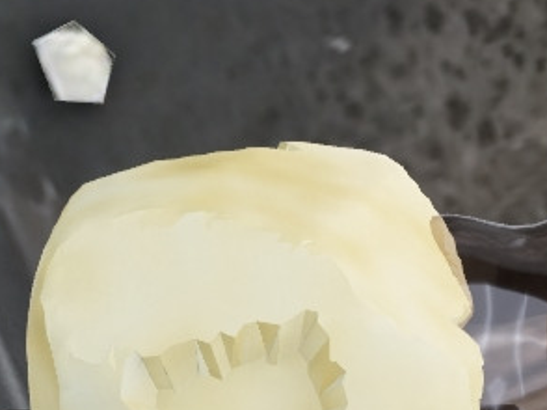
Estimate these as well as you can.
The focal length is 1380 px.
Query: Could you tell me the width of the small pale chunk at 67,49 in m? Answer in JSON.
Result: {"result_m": 0.020}
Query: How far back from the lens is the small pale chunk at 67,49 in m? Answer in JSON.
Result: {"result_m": 0.382}
